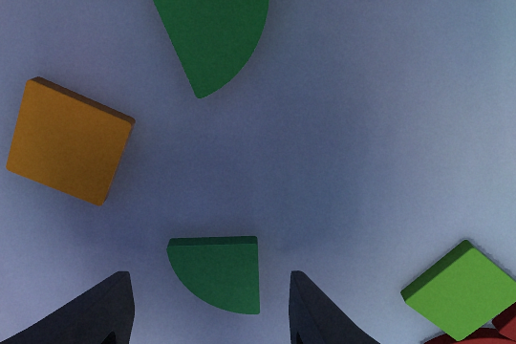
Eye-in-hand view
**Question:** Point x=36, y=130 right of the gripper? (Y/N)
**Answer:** N

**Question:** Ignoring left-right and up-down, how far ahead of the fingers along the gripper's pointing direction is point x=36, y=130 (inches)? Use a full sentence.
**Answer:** Looking down the gripper's axis, the fingertips are behind point x=36, y=130 by 0.5 in.

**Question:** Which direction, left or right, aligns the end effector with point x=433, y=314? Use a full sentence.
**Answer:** The side of the gripper that point x=433, y=314 is on is the right.

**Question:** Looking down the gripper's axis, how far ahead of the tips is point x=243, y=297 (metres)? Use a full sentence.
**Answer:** The remaining forward travel before the fingers are even with point x=243, y=297 is 0.011 m.

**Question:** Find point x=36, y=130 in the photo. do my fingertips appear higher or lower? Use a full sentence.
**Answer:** The fingertips are lower in the photo.

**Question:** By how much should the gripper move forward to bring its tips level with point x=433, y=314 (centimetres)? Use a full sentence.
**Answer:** The approach-axis offset between the TCP and point x=433, y=314 is 1.1 cm.

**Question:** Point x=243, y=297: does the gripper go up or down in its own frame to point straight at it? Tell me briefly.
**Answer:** Move the gripper down.

